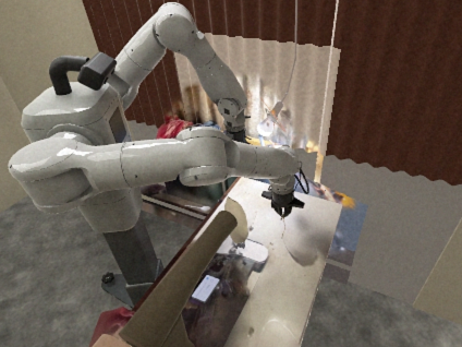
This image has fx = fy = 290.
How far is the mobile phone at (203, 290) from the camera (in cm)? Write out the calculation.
Actual span ≈ 8.3 cm
Edge pixels: (197, 299), (214, 277)
Apparent span = √((214 − 197)² + (299 − 277)²) = 28 px
Depth = focal length × actual span ÷ apparent span = 290 × 8.3 ÷ 28 = 86.0 cm
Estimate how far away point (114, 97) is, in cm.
76.3
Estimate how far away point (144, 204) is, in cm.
186.6
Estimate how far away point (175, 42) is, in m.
0.802
